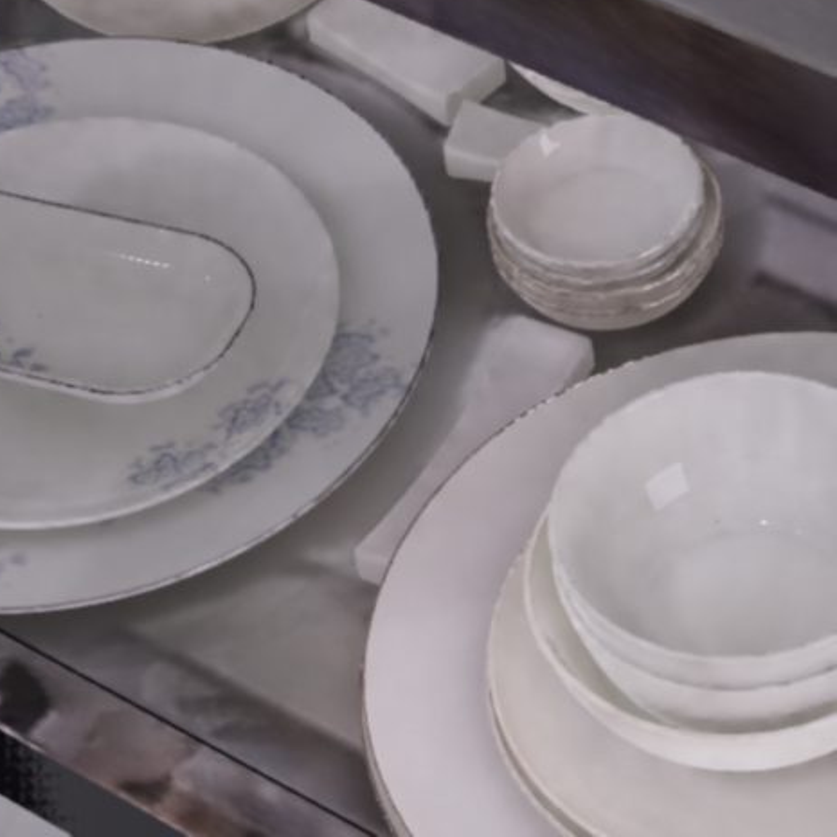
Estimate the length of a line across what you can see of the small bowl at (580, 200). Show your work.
Physical size ≈ 7.2 cm
Edges: (491, 195), (702, 195)
Apparent size = 702 - 491 = 211 px
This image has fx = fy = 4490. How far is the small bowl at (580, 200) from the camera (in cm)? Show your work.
Depth = focal length * physical size / apparent size = 4490 * 7.2 / 211 = 153.2 cm
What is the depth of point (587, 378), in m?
1.498
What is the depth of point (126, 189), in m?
1.621
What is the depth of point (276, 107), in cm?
163.0
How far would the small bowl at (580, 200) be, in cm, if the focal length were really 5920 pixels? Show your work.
Depth = focal length * physical size / apparent size = 5920 * 7.2 / 211 = 202.0 cm
